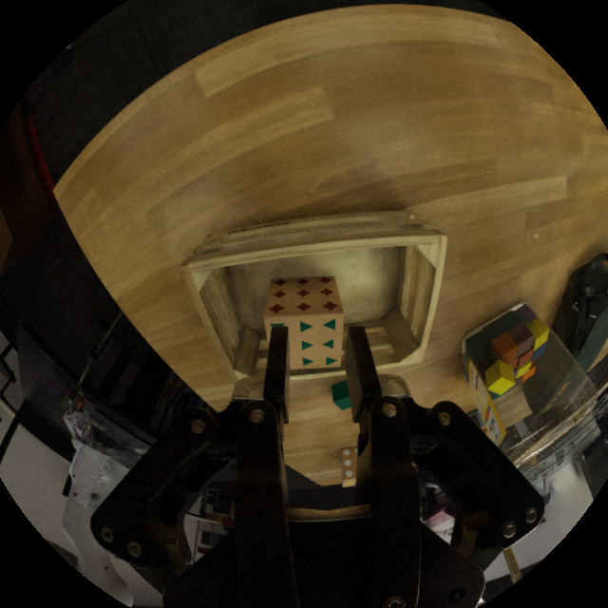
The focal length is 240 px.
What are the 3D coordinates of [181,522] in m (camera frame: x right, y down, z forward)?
(-0.041, 0.074, 0.050)

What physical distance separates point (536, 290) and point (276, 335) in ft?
1.106

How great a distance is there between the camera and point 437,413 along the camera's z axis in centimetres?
6.3

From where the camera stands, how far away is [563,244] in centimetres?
17.3

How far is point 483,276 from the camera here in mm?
203

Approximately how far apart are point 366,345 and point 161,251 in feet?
0.610

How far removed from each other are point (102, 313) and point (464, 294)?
1.657m

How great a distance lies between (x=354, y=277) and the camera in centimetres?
20.0

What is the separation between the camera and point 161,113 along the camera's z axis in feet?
0.389

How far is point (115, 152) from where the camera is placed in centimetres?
12.9

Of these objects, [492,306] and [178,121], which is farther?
[492,306]

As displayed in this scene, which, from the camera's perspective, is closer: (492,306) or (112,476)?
(492,306)

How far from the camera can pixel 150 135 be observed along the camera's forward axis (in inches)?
5.00

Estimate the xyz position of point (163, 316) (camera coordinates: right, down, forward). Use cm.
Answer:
(-14.7, 1.3, 22.4)

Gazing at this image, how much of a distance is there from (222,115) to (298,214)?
9.6 cm

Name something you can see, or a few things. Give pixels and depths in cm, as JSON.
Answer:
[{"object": "clear jar", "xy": [534, 424], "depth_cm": 12.5}, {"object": "wooden crate", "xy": [368, 254], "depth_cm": 18.8}]

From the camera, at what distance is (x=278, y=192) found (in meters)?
0.162

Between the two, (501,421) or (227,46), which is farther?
(501,421)
